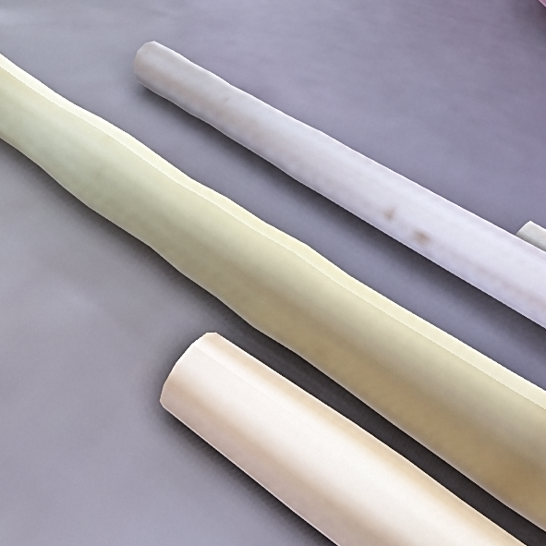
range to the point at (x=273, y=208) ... 11 centimetres
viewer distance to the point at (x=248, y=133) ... 12 centimetres
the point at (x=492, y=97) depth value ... 18 centimetres
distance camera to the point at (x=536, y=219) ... 13 centimetres
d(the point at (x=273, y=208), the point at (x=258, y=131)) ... 2 centimetres
